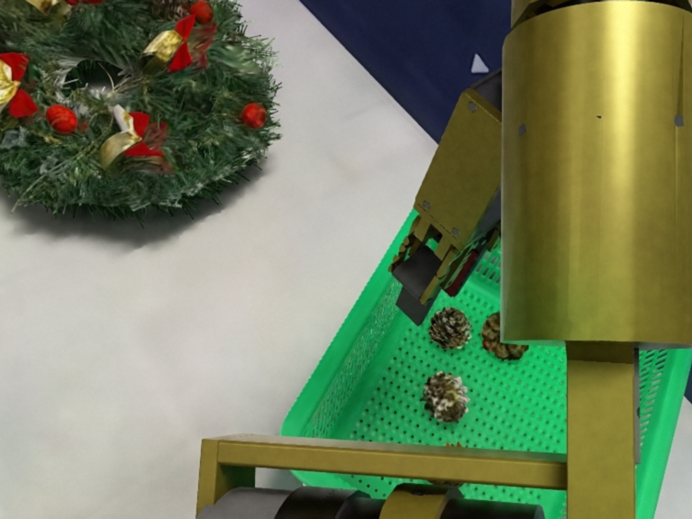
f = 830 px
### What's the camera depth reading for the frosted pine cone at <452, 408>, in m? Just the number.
0.690

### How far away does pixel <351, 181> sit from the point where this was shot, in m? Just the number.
0.838

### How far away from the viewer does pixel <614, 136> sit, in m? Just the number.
0.243

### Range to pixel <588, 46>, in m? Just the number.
0.249

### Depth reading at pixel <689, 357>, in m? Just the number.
0.689

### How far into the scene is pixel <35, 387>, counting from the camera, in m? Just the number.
0.643

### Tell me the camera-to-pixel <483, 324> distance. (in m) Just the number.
0.774

